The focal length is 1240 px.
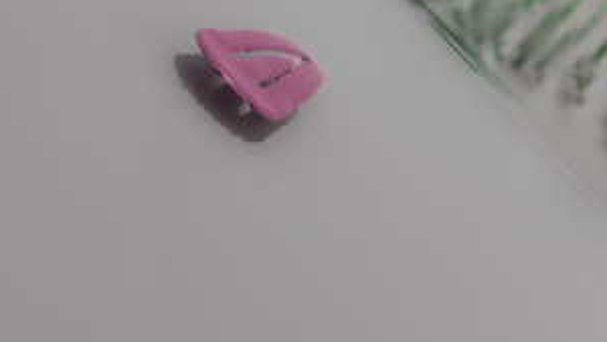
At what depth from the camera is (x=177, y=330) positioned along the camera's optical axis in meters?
0.089

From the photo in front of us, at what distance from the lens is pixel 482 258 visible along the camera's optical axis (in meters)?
0.175

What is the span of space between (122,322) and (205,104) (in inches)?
1.97

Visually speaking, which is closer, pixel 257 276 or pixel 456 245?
pixel 257 276

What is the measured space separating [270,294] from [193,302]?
14 mm

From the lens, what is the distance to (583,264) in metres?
0.232

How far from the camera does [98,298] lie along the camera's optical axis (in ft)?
0.273

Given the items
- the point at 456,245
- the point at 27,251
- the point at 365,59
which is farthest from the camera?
the point at 365,59

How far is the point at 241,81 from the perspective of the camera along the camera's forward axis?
5.14 inches

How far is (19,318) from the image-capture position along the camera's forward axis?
7.4 cm

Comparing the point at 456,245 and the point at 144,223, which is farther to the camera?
the point at 456,245

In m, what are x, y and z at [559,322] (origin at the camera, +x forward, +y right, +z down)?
(0.182, 0.037, 0.022)

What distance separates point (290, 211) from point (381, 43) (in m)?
0.116

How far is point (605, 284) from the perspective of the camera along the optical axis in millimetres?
234

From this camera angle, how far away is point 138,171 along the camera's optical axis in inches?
4.10

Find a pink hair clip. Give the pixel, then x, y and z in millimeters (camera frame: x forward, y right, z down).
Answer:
(310, 79), at (151, 1, -11)

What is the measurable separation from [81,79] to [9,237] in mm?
31

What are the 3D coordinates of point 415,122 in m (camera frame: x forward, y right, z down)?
(0.208, 0.019, -0.008)
